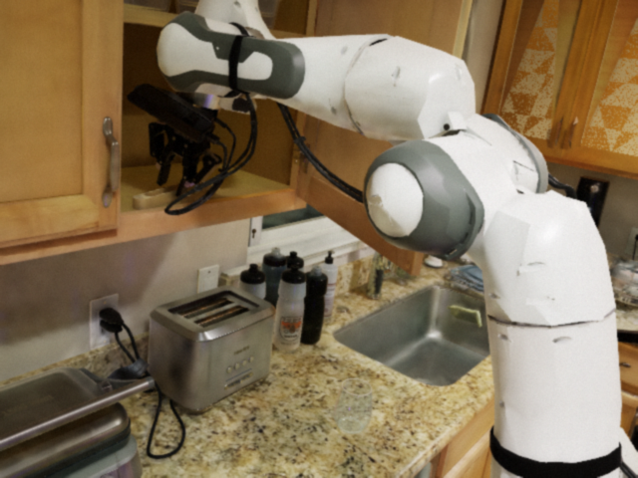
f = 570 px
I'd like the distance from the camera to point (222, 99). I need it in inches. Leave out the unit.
34.8
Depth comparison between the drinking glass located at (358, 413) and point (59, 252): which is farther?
drinking glass located at (358, 413)
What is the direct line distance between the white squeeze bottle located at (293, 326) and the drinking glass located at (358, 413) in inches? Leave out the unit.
14.9
